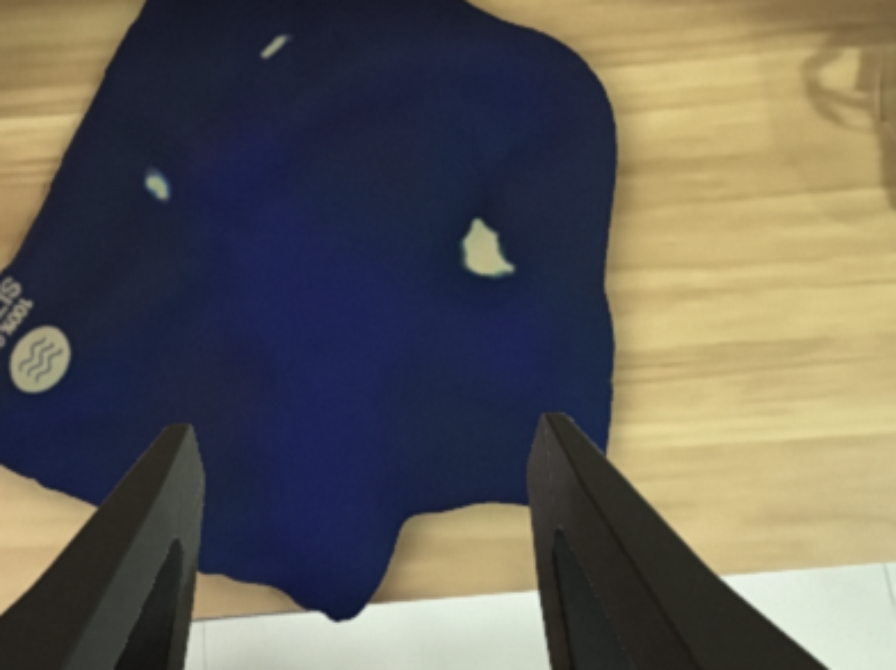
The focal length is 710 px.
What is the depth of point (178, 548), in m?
0.09
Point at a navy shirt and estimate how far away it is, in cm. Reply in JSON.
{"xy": [188, 249], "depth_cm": 31.8}
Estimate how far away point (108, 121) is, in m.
0.33
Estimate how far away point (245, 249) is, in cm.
31.6
